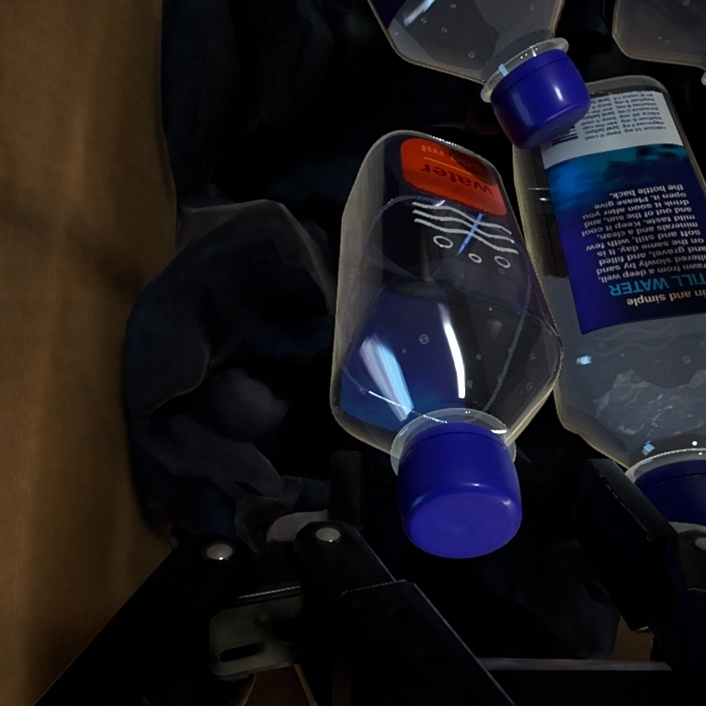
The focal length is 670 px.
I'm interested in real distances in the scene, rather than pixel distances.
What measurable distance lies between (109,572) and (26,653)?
66 millimetres

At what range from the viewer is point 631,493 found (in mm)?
142

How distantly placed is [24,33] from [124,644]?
0.176 m

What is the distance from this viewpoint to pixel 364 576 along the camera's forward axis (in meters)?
0.104

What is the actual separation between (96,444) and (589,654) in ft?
0.573

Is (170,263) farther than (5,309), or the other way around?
(170,263)

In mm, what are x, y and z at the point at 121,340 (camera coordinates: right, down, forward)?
(-89, -5, 258)

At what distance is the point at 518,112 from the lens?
22.7 centimetres

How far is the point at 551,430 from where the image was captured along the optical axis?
9.29 inches

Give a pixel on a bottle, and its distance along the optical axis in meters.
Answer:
(423, 241), 0.201 meters

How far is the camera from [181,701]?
93mm

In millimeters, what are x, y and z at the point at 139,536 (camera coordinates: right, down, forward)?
(-85, 73, 264)

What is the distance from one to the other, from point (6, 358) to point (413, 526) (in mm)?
110

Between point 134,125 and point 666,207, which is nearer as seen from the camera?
point 666,207

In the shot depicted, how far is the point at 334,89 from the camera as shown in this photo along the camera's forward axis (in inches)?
11.28

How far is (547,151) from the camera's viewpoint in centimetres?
24.7

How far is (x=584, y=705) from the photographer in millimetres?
84
